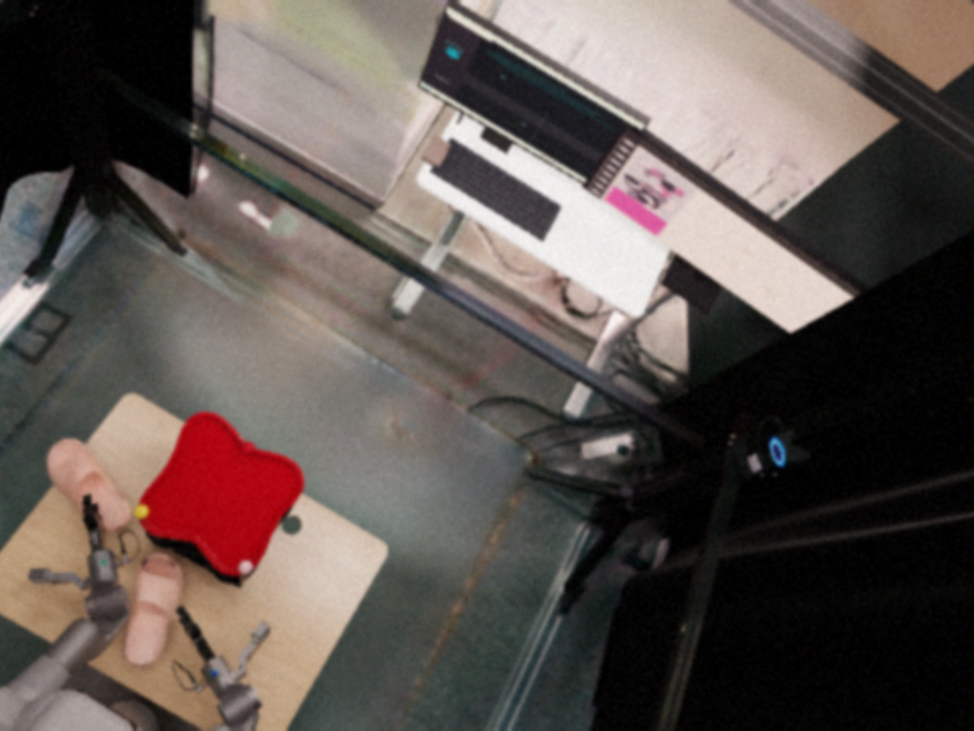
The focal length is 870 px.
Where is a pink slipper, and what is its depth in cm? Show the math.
Position in the image: (155, 589)
Opposite edges: (142, 665), (164, 554)
Span in the image = sqrt((164 - 142)^2 + (665 - 554)^2) = 113 px
Real span ≈ 25.9 cm
Distance from the camera = focal length * real span / span in the image = 870 * 25.9 / 113 = 199.4 cm
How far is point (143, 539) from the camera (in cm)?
215.9
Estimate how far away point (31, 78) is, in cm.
246.8
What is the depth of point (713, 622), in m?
2.452
